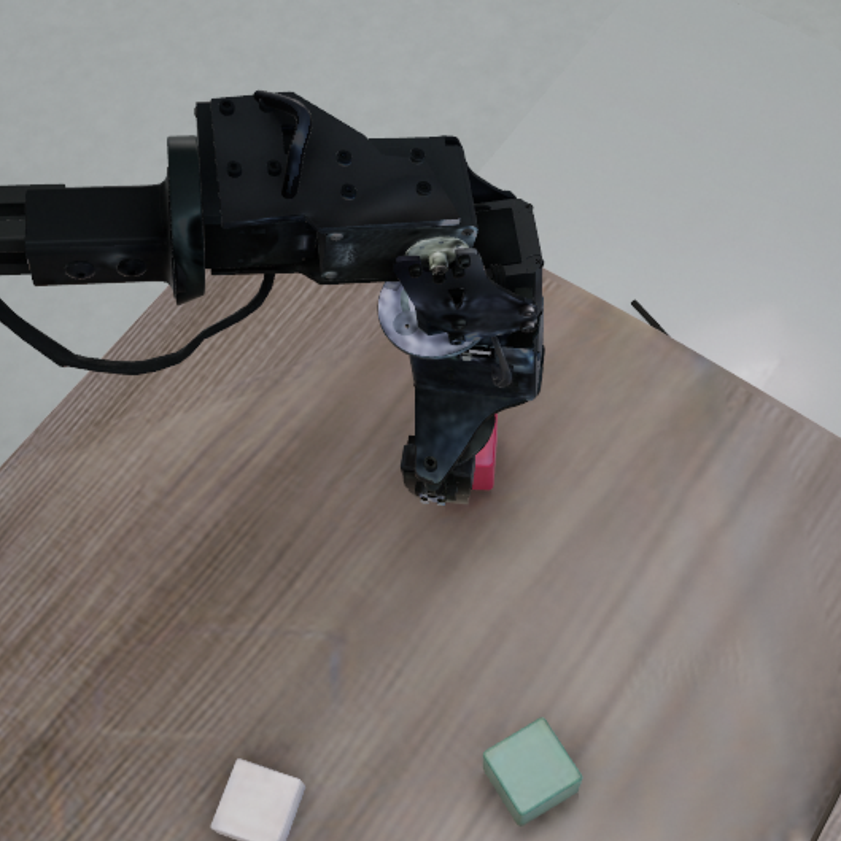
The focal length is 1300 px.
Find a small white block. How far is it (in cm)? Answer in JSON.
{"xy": [264, 824], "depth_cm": 53.8}
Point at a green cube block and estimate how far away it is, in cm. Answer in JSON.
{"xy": [546, 775], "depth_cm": 52.7}
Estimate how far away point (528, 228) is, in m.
0.437
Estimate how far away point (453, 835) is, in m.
0.547
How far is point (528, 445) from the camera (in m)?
0.631
